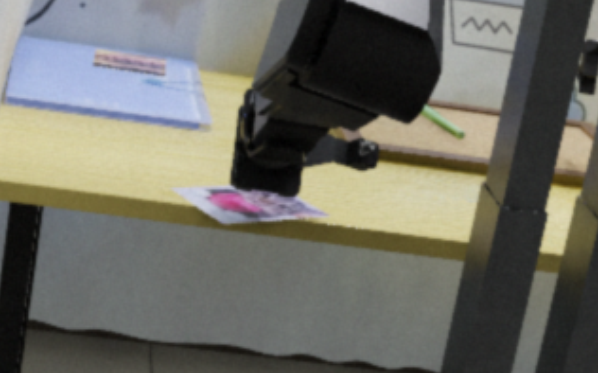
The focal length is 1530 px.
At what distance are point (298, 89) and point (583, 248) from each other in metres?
0.386

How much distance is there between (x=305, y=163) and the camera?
1506 mm

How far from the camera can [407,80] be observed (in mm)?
1086

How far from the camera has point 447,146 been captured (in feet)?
6.385

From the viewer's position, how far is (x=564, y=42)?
133.0 centimetres

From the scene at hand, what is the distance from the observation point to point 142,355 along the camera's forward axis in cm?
301.6

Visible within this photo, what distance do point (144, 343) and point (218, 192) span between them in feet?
4.856

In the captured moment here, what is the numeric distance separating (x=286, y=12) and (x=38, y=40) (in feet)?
3.295

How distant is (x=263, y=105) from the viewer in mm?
1341

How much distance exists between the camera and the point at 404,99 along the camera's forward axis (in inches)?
43.18

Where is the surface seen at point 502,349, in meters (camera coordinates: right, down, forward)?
(0.187, 0.150, 1.412)

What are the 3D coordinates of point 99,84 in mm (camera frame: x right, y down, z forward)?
(-253, -130, 1946)

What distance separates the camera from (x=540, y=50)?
1.329 metres

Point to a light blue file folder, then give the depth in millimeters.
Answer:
[120,97], 1902 millimeters
